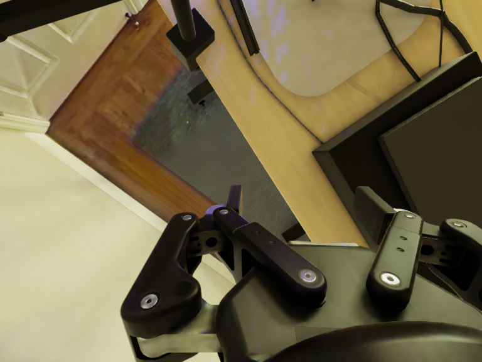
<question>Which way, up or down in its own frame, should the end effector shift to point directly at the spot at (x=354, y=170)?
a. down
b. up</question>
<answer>a</answer>
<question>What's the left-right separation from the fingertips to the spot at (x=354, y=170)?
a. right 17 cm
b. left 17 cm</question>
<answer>a</answer>
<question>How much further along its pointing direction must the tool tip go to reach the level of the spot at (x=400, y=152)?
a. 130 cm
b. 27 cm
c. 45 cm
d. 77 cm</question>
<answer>b</answer>
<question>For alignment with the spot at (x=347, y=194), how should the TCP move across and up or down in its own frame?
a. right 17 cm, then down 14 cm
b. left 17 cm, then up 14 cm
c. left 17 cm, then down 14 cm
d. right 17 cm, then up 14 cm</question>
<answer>a</answer>
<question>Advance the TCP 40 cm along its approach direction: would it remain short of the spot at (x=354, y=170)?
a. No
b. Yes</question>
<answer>a</answer>
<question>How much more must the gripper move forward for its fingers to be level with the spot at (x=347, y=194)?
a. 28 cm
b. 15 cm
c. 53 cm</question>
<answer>a</answer>
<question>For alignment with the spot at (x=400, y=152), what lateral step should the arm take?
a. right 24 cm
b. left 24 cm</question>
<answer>a</answer>
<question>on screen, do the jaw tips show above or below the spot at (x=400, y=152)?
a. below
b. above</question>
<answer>a</answer>
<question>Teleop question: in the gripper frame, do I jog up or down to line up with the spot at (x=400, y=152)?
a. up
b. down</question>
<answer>b</answer>
